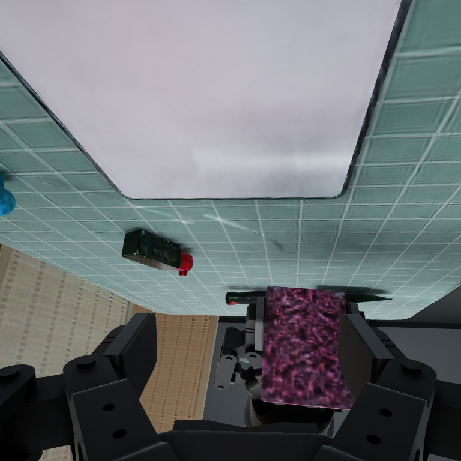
EE-frame delta to the spot at pixel [225, 182] = left by 21 mm, up by 54 mm and forward by 210 mm
closest to end effector among the black rectangular container at pixel [161, 254] and the spot at pixel [122, 141] = the spot at pixel [122, 141]
the spot at pixel [199, 8] distance from lens = 184 mm
finger alignment to the spot at pixel [199, 8] = left by 24 mm and up by 144 mm
